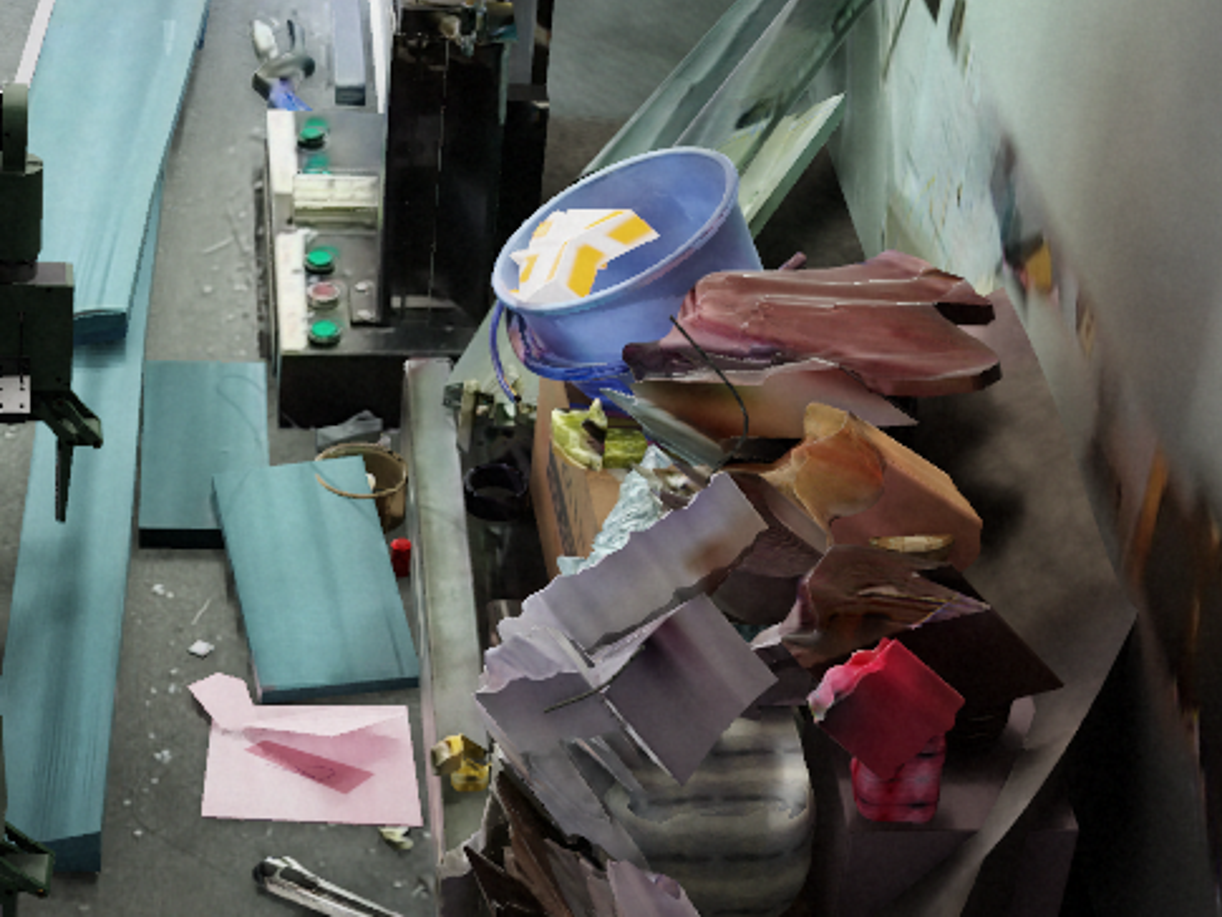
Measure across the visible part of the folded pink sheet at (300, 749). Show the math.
Real span ≈ 15.4 cm
Edges: (209, 745), (412, 755)
Apparent span = √((412 - 209)² + (755 - 745)²) = 203 px
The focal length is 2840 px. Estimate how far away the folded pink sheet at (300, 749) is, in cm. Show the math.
Depth = focal length · real span / apparent span = 2840 · 15.4 / 203 = 215.4 cm
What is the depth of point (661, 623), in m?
1.78
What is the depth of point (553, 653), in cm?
175.5
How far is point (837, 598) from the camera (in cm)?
188.7
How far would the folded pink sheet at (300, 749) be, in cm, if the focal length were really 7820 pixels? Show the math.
Depth = focal length · real span / apparent span = 7820 · 15.4 / 203 = 593.2 cm
